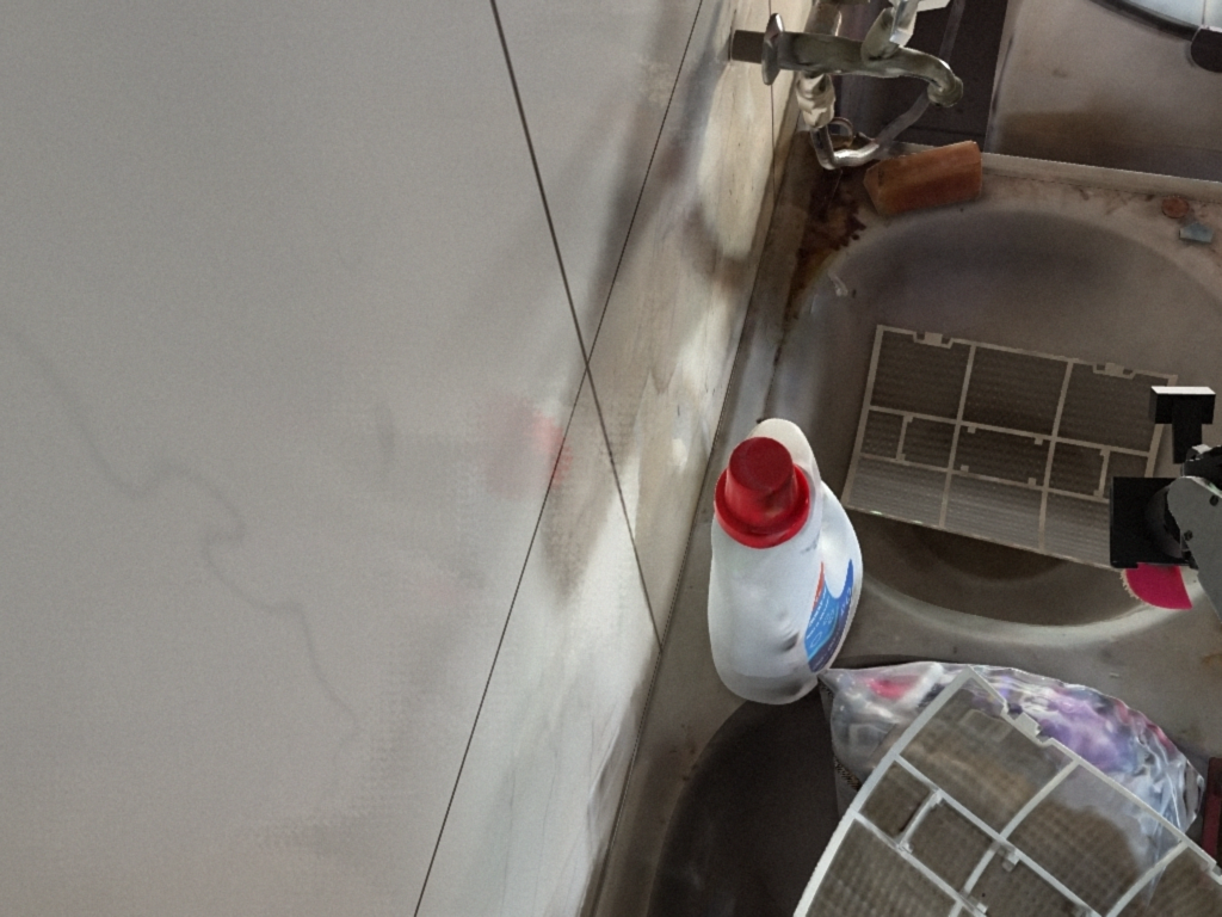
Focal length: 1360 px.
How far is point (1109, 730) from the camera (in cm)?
104.5
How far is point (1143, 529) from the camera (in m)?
1.030
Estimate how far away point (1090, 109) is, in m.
1.498
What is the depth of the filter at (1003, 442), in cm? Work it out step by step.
Actual size ≈ 29.3 cm
Edges: (861, 413), (1152, 474)
Apparent size = √((1152 − 861)² + (474 − 413)²) = 297 px
Distance from the camera = focal length × actual size ÷ apparent size = 1360 × 29.3 ÷ 297 = 134.2 cm
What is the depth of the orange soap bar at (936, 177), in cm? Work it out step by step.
Actual size ≈ 11.1 cm
Edges: (868, 192), (982, 167)
Apparent size = √((982 − 868)² + (192 − 167)²) = 117 px
Distance from the camera = focal length × actual size ÷ apparent size = 1360 × 11.1 ÷ 117 = 129.0 cm
